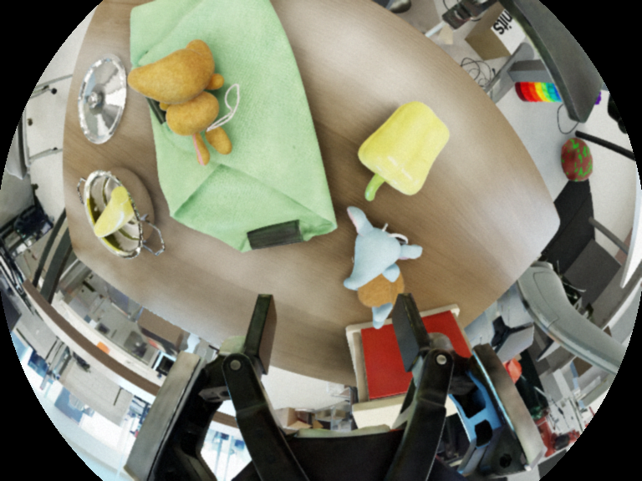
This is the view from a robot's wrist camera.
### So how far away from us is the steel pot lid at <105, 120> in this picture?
12.5 cm from the camera.

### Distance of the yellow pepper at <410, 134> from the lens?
About 11.1 cm from the camera.

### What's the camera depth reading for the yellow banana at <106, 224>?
Close to 15.7 cm.

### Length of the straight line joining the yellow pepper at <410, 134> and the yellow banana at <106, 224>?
Roughly 28.2 cm.

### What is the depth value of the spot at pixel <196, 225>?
Somewhere near 18.3 cm.

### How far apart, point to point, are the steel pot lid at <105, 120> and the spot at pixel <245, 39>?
roughly 17.0 cm

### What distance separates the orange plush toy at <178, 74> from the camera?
It's 7.6 cm away.

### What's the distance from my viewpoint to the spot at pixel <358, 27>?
Approximately 10.4 cm.

